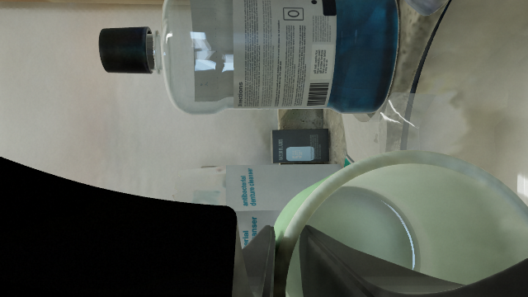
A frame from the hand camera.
What length does the small blade box at (296, 148) have, in m? Return JSON.
Answer: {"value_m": 0.089}
Quick check: width of the small blade box at (296, 148), in m? Return JSON.
Answer: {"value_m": 0.050}
i need the depth for the small blade box at (296, 148)
I need it in m. Return JSON.
Answer: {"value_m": 0.589}
